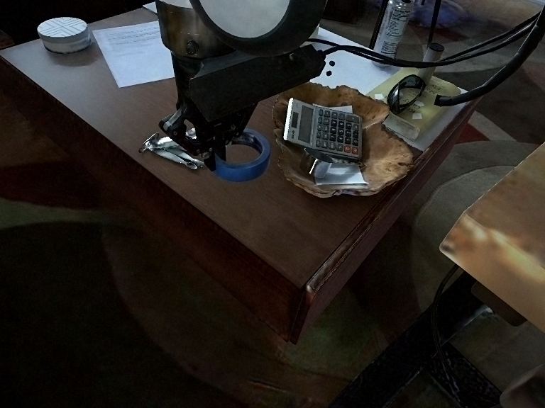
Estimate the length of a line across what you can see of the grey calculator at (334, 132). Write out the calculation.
Real span ≈ 14.3 cm
Endpoints: (286, 120), (361, 139)
Apparent span = √((361 − 286)² + (139 − 120)²) = 77 px
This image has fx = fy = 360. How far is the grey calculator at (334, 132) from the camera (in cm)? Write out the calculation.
Distance = focal length × real span ÷ apparent span = 360 × 14.3 ÷ 77 = 66.9 cm
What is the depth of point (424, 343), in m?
0.696
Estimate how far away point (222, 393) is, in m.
0.763
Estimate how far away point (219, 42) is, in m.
0.349
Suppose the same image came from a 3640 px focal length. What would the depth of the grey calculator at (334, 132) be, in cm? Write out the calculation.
Distance = focal length × real span ÷ apparent span = 3640 × 14.3 ÷ 77 = 676.0 cm
